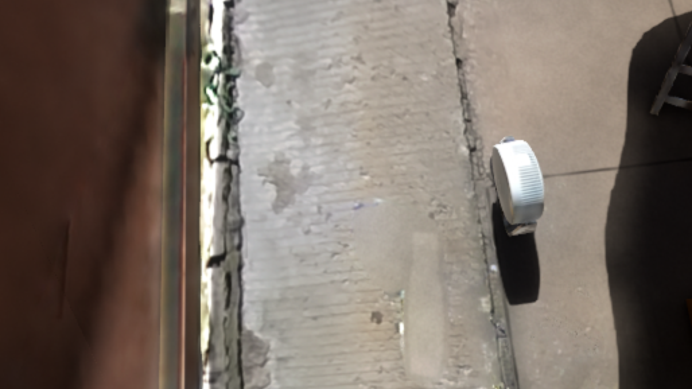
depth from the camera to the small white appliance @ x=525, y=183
The small white appliance @ x=525, y=183 appears at a camera distance of 4 feet.
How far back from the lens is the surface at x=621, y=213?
The depth at the surface at x=621, y=213 is 4 feet.
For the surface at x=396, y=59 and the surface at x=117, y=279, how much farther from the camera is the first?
From the viewpoint, the surface at x=396, y=59 is farther than the surface at x=117, y=279 by approximately 1 foot.
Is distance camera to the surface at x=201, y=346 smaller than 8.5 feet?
yep
